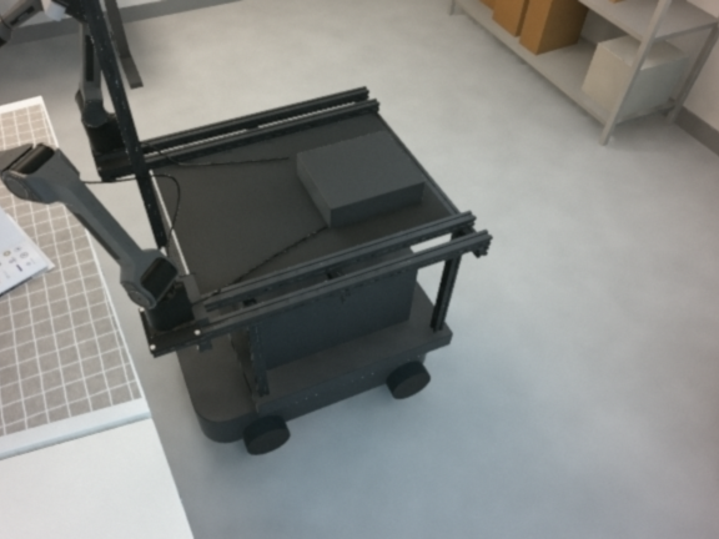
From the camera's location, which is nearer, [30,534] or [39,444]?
[30,534]

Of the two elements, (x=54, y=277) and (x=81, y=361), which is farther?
(x=54, y=277)

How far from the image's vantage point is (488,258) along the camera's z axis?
2.423 m

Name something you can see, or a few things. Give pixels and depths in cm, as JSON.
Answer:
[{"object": "storage box", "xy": [352, 190], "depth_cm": 147.7}]

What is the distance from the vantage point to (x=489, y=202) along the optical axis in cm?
263.8

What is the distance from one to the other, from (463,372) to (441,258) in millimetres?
764

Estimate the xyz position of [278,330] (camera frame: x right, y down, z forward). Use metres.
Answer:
(-0.221, 0.166, 1.625)

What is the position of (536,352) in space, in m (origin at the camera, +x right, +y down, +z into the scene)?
(0.617, 0.291, 2.143)

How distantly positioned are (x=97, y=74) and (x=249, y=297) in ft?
2.160

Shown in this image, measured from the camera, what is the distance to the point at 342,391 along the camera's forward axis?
1873 mm

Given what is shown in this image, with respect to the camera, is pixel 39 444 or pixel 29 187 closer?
pixel 29 187

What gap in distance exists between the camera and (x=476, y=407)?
1991 mm

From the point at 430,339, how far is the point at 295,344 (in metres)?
0.424

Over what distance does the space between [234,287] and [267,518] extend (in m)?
0.791

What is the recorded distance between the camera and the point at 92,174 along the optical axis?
2.653 meters

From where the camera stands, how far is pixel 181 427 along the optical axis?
188.5 centimetres

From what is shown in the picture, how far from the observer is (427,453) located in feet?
6.158

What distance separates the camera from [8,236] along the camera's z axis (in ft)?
4.389
